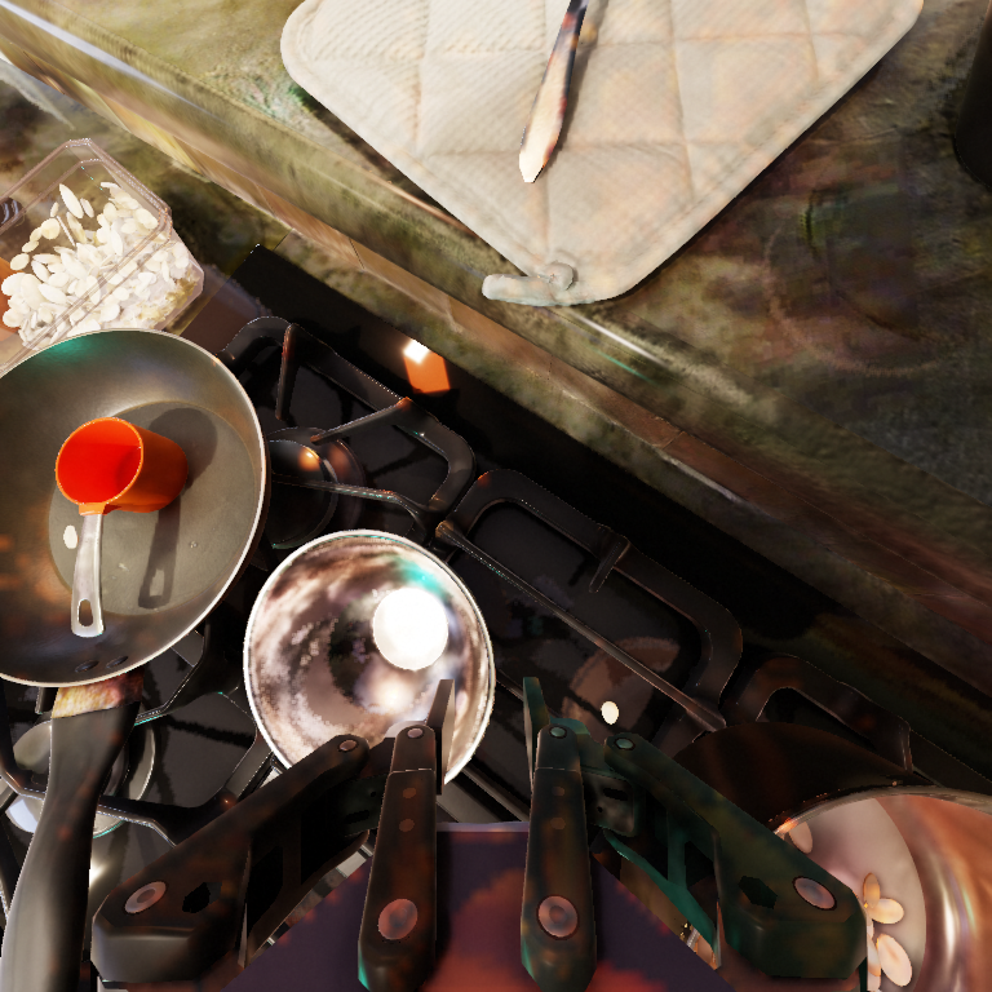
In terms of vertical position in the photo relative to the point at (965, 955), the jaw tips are further up.
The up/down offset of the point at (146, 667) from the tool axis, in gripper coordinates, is 4.2 cm down.
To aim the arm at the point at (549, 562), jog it 4.2 cm right and 3.7 cm up.
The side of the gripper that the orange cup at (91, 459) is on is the left.
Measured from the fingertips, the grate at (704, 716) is 13.5 cm away.
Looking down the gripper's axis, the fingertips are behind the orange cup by 8.0 cm.
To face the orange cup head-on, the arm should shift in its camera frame up.
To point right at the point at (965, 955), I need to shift 22.3 cm right and 13.0 cm down.
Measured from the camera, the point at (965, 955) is 18.7 cm away.
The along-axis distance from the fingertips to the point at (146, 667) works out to 13.3 cm.
